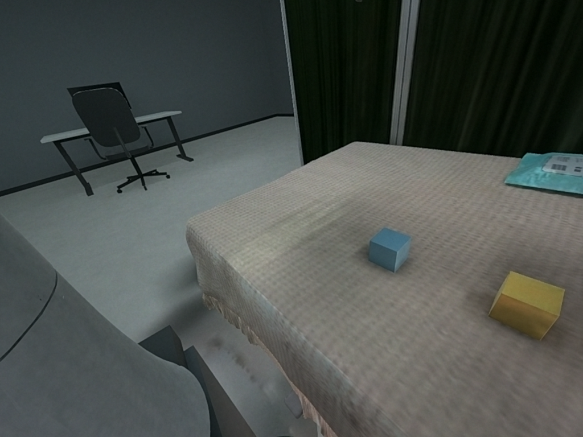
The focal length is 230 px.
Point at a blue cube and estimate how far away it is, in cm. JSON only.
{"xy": [391, 242], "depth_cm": 27.4}
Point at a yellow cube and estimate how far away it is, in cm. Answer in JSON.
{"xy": [542, 309], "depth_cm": 18.1}
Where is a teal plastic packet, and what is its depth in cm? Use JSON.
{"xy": [548, 168], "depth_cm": 38.7}
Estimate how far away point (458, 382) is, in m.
0.18
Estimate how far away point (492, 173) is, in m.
0.45
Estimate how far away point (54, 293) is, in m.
0.09
